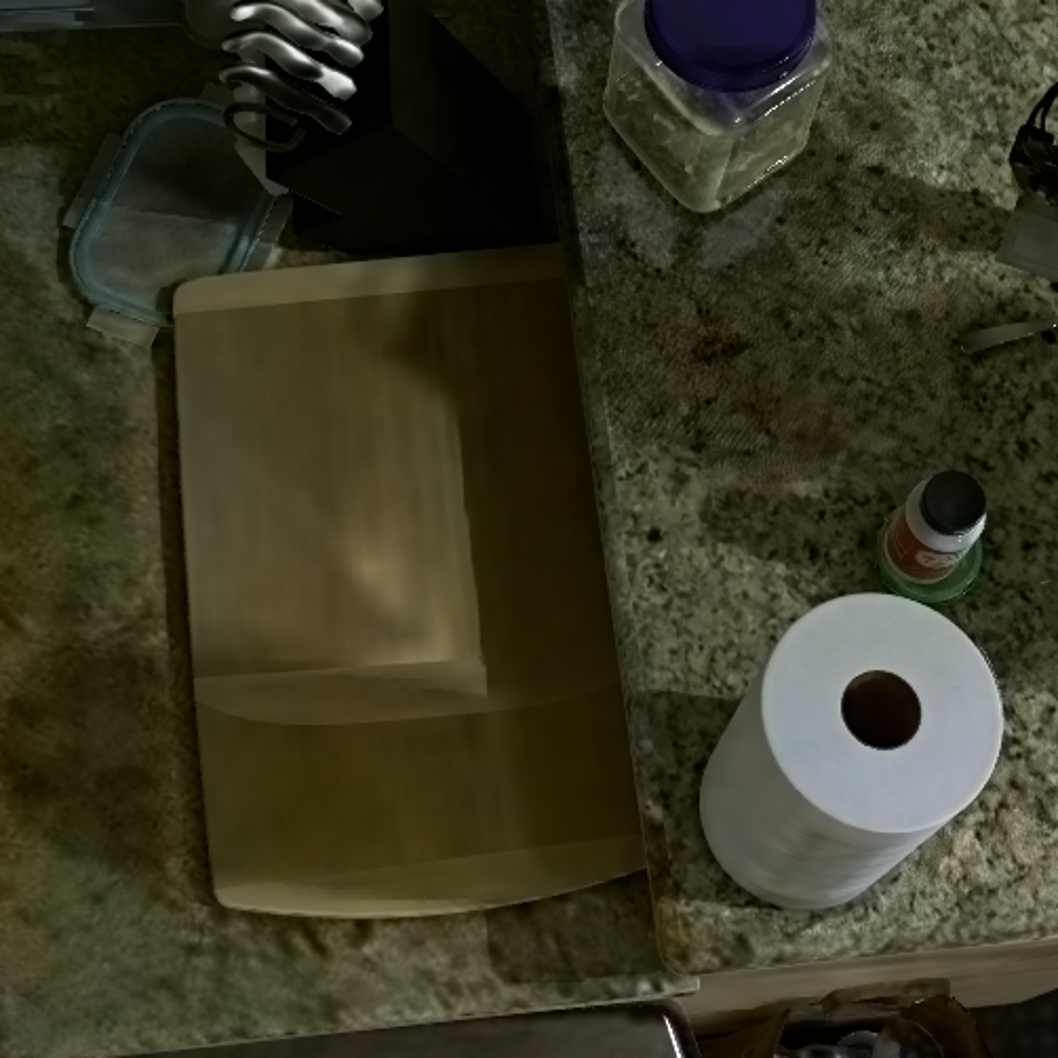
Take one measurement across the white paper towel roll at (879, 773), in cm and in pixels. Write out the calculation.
Real size: about 12.7 cm
Endpoints: (746, 695), (954, 817)
Size in the image = sqrt((954 - 746)^2 + (817 - 695)^2) = 241 px
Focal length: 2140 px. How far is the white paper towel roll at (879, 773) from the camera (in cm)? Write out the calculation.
Distance = focal length * real size / size in the image = 2140 * 12.7 / 241 = 112.8 cm
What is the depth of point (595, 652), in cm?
153.5
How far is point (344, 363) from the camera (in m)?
1.621
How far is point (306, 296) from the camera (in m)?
1.643
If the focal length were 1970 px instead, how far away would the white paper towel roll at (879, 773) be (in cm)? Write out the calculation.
Distance = focal length * real size / size in the image = 1970 * 12.7 / 241 = 103.8 cm
